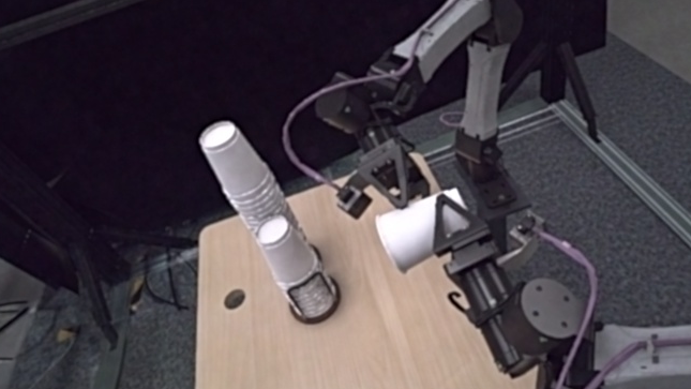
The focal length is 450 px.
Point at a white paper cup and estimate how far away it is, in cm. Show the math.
Location: (285, 249)
Opposite edges: (270, 217), (302, 280)
Apparent size = √((302 − 270)² + (280 − 217)²) = 71 px
Real size ≈ 12.9 cm
Distance from the camera = focal length × real size ÷ apparent size = 450 × 12.9 ÷ 71 = 81.8 cm
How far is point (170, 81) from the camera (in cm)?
204.8
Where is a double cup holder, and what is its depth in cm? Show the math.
Location: (338, 301)
Opposite edges: (291, 313), (338, 285)
Apparent size = √((338 − 291)² + (313 − 285)²) = 55 px
Real size ≈ 10.9 cm
Distance from the camera = focal length × real size ÷ apparent size = 450 × 10.9 ÷ 55 = 89.2 cm
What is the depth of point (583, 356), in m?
0.469
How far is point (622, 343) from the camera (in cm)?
43.9
